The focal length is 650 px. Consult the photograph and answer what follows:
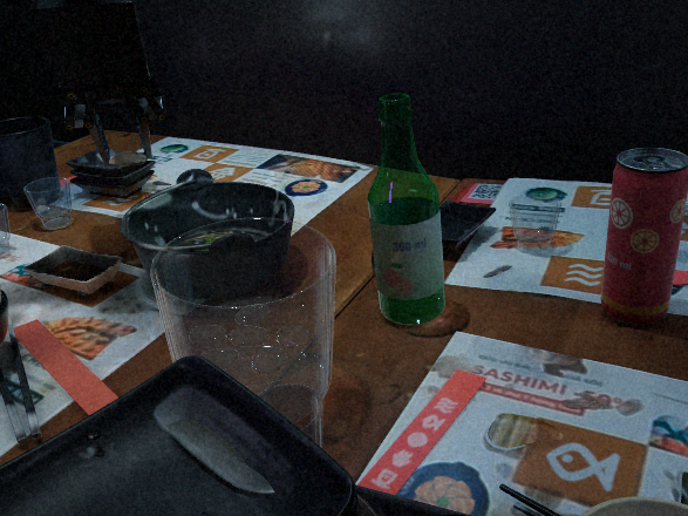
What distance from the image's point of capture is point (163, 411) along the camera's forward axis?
13.97 inches

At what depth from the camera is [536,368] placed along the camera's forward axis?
522 millimetres

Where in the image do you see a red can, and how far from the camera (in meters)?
(651, 212), 0.513 meters

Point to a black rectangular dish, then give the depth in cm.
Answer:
(111, 190), 88.4 cm

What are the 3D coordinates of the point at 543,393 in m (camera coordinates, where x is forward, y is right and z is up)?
(0.496, 0.153, -0.104)

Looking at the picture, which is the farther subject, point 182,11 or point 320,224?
point 182,11

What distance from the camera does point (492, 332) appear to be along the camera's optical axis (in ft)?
1.911

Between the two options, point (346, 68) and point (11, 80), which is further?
point (11, 80)

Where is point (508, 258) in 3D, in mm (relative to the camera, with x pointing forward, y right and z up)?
(697, 177, -1)

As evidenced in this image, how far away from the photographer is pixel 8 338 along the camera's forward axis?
61.0cm

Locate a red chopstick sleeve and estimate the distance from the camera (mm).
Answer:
[41,344], 598 mm

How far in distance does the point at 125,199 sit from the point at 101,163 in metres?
0.080

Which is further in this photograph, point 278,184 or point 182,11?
point 182,11

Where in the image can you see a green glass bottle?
[395, 203]

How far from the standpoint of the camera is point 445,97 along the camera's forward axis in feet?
4.982

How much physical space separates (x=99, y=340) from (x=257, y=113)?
1.259m

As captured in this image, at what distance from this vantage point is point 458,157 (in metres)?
1.540

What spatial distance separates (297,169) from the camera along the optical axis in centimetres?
96.6

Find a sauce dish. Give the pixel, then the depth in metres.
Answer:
[94, 271], 0.692 metres

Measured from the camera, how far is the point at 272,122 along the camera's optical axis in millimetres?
1754

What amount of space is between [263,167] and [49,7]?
0.412 m

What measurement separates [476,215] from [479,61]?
0.818 metres
